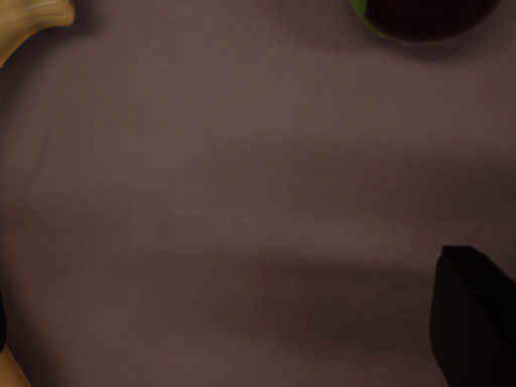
How far forward must the end effector still travel before its fingertips come level with the spot at (x=165, y=301)? Report lengths in inches. Answer: 3.8 inches.
You're trying to reach the spot at (x=287, y=167). Move left or right? Answer: Right.
Can you tell me the distance from the gripper's fingers to the spot at (x=354, y=331)? Report lengths in inches. Answer: 5.5 inches.
Tool tip moves 8 inches along its heading. Still short of the spot at (x=287, y=167) afterwards? Reply YES or NO. Answer: NO.
Before grasping the spot at (x=165, y=301), what lateral and vertical alignment move is needed? Report lengths in inches. Answer: 1.2 inches left / 2.7 inches down.
